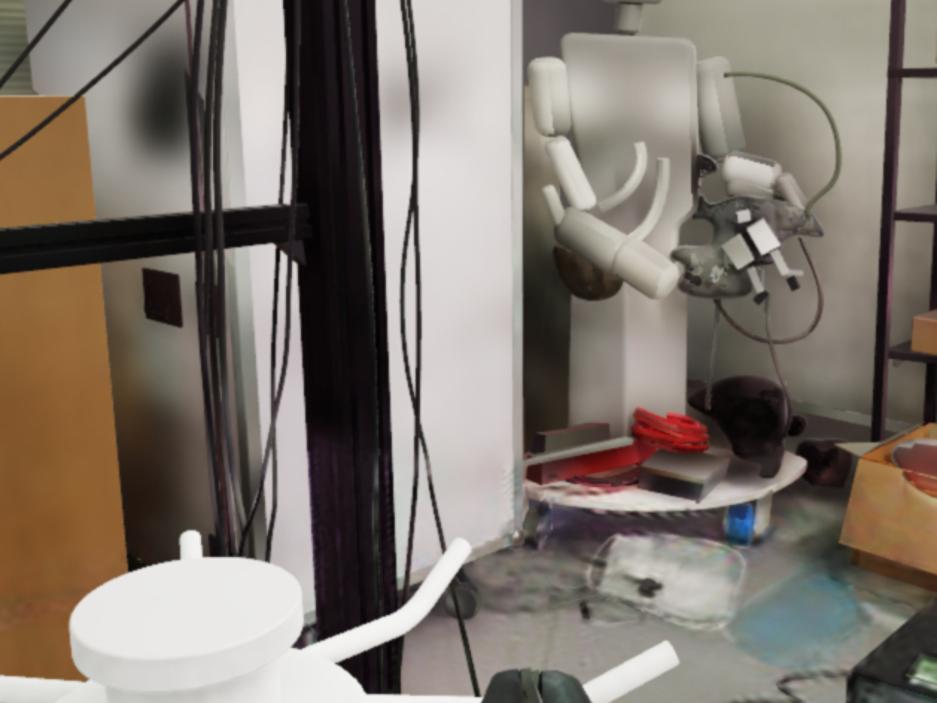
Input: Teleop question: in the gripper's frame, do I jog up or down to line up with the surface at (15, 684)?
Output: Down.
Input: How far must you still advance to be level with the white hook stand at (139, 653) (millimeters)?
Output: Approx. 17 millimeters.
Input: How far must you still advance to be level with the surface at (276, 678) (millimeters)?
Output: Approx. 26 millimeters.
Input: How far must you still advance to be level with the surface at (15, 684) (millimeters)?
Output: Approx. 39 millimeters.
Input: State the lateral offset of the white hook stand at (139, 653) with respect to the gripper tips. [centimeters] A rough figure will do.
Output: 4 centimeters to the left.
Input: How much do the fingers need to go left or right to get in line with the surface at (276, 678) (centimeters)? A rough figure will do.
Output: 3 centimeters to the left.
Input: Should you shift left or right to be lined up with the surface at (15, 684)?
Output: Left.
